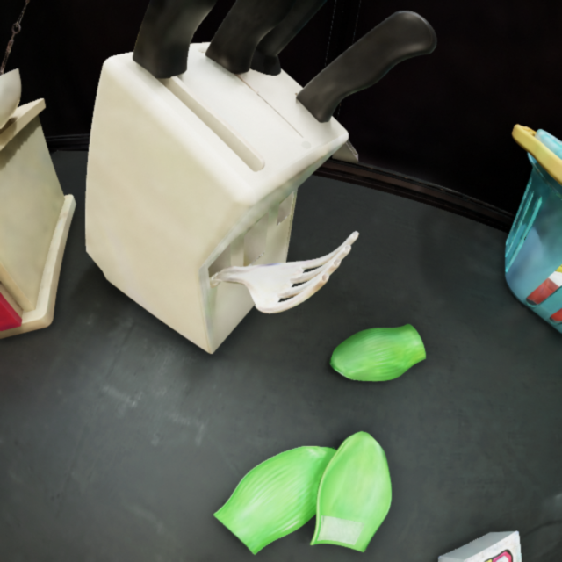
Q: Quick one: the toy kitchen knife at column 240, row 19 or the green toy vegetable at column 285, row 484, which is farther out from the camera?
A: The green toy vegetable
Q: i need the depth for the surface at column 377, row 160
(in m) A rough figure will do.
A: About 0.29 m
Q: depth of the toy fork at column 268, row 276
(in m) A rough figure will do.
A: About 0.09 m
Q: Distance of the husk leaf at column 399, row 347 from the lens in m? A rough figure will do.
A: About 0.15 m
